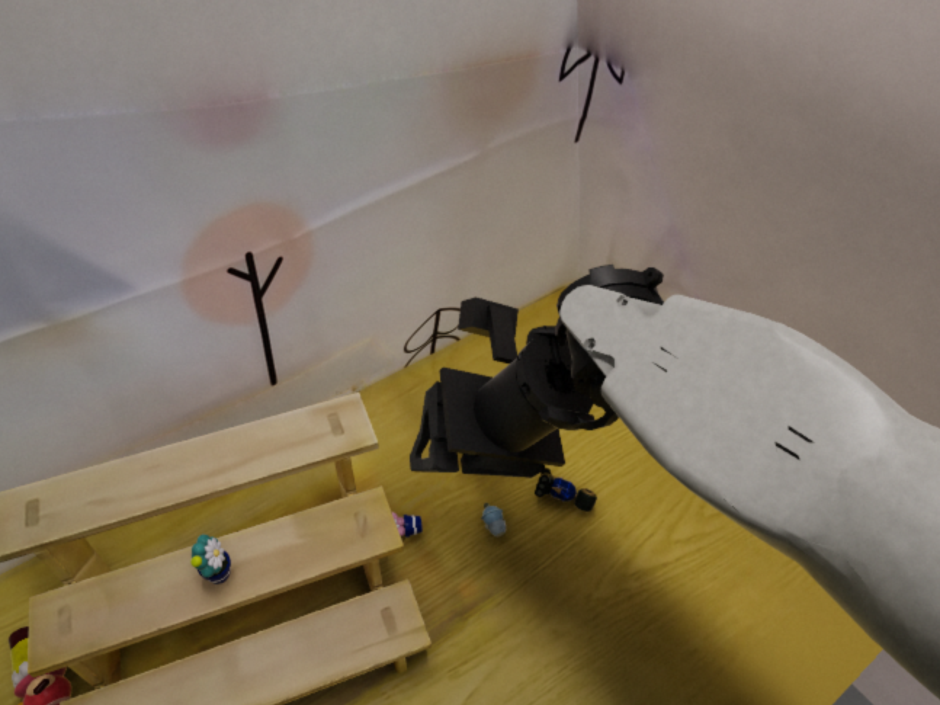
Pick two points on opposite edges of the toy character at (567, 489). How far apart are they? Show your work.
True size ~ 6.1 cm
Opposite edges: (537, 480), (595, 499)
Size in pixels = sqrt((595 - 537)**2 + (499 - 480)**2) = 61 px
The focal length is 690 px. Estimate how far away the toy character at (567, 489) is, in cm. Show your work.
Distance from the camera = focal length * true size / size in pixels = 690 * 6.1 / 61 = 69.0 cm
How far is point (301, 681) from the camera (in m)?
0.552
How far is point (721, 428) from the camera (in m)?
0.325
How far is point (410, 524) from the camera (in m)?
0.677
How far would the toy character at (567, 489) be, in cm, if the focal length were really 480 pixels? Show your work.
Distance from the camera = focal length * true size / size in pixels = 480 * 6.1 / 61 = 48.0 cm
